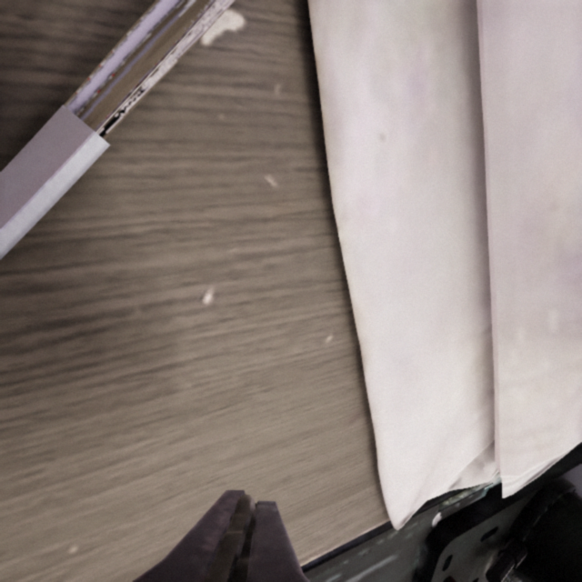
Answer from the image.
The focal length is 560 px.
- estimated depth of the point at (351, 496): 0.224 meters.
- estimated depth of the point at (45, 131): 0.093 meters.
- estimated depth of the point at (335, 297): 0.170 meters.
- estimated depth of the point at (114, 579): 0.164 meters.
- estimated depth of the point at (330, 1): 0.119 meters.
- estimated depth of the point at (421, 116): 0.149 meters.
